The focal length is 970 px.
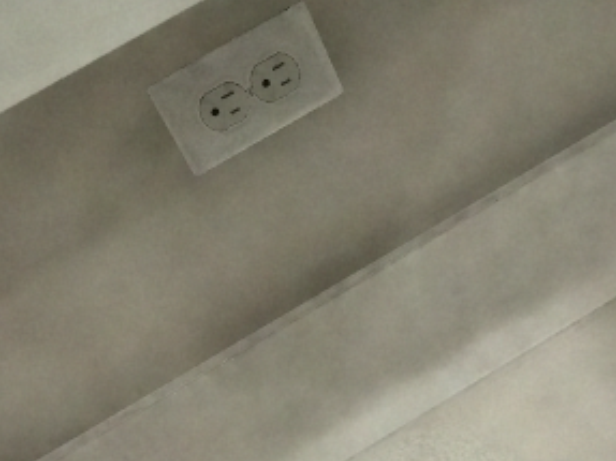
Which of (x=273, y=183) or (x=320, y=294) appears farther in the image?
(x=320, y=294)

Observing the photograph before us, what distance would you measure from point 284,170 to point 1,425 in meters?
0.28

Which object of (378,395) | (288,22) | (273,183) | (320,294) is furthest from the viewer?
(378,395)

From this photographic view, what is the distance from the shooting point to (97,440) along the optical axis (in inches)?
27.91

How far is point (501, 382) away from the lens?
0.80 metres

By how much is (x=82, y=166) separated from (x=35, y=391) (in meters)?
0.17

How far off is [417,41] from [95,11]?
41.2 cm

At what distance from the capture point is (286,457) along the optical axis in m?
0.78

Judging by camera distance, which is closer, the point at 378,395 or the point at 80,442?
the point at 80,442

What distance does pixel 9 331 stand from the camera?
66.2 cm

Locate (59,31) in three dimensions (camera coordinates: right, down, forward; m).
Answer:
(-0.076, -0.061, 0.292)

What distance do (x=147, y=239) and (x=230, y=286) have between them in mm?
76

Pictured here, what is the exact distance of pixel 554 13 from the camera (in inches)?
27.68

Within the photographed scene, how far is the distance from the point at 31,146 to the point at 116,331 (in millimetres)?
153

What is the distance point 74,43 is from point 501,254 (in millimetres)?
524

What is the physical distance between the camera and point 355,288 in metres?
0.73

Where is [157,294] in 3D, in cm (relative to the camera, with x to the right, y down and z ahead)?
(-10.8, 4.6, 69.0)

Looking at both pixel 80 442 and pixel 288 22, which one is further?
pixel 80 442

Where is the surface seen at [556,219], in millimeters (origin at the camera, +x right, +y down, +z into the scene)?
(196, -8, 768)

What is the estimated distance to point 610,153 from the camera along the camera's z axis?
2.485 feet

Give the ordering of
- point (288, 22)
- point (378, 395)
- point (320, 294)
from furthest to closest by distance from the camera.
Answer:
point (378, 395) → point (320, 294) → point (288, 22)

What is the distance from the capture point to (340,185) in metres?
0.70

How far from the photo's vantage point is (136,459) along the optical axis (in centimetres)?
72.8
